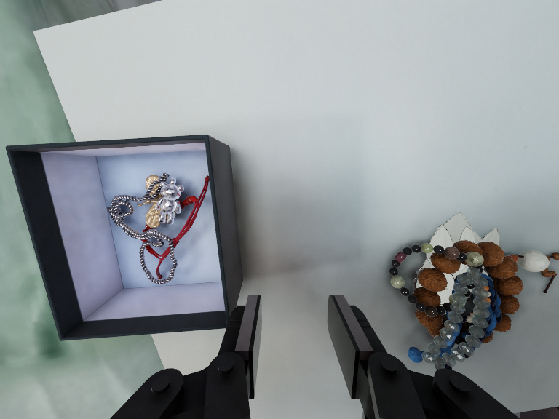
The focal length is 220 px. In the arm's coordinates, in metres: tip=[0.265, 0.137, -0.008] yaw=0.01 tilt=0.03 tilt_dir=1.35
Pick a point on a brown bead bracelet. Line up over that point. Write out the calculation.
Brown bead bracelet: pixel (492, 251)
Where the gripper would land: (287, 255)
Error right in the picture ≈ 0.159 m
Error up in the picture ≈ 0.011 m
Picture right, in the arm's axes = (cos(yaw), sin(yaw)) = (cos(0.01), sin(0.01)) = (1.000, 0.010)
Picture up, in the arm's axes = (-sin(yaw), cos(yaw)) = (-0.010, 1.000)
Move = error right × picture right + error up × picture up = 0.159 × (1.000, 0.010) + 0.011 × (-0.010, 1.000) = (0.159, 0.013) m
Target = tip + move = (0.265, 0.137) + (0.159, 0.013) = (0.424, 0.150) m
Length of the move = √(0.159² + 0.013²) = 0.160 m
Lined up already (within 0.02 m)? 0.160 ≥ 0.02, so no
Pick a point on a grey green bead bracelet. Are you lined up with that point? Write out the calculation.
Grey green bead bracelet: pixel (466, 348)
Where the gripper would land: (287, 255)
Error right in the picture ≈ 0.133 m
Error up in the picture ≈ -0.058 m
Picture right, in the arm's axes = (cos(yaw), sin(yaw)) = (cos(0.01), sin(0.01)) = (1.000, 0.010)
Picture up, in the arm's axes = (-sin(yaw), cos(yaw)) = (-0.010, 1.000)
Move = error right × picture right + error up × picture up = 0.133 × (1.000, 0.010) + (-0.058) × (-0.010, 1.000) = (0.134, -0.057) m
Target = tip + move = (0.265, 0.137) + (0.134, -0.057) = (0.399, 0.080) m
Length of the move = √(0.134² + (-0.057)²) = 0.146 m
Lined up (within 0.02 m)? 0.146 ≥ 0.02, so no
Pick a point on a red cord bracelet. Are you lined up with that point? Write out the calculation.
Red cord bracelet: pixel (186, 225)
Where the gripper would land: (287, 255)
Error right in the picture ≈ -0.073 m
Error up in the picture ≈ 0.036 m
Picture right, in the arm's axes = (cos(yaw), sin(yaw)) = (cos(0.01), sin(0.01)) = (1.000, 0.010)
Picture up, in the arm's axes = (-sin(yaw), cos(yaw)) = (-0.010, 1.000)
Move = error right × picture right + error up × picture up = -0.073 × (1.000, 0.010) + 0.036 × (-0.010, 1.000) = (-0.073, 0.035) m
Target = tip + move = (0.265, 0.137) + (-0.073, 0.035) = (0.192, 0.172) m
Length of the move = √((-0.073)² + 0.035²) = 0.081 m
Lined up (within 0.02 m)? 0.081 ≥ 0.02, so no
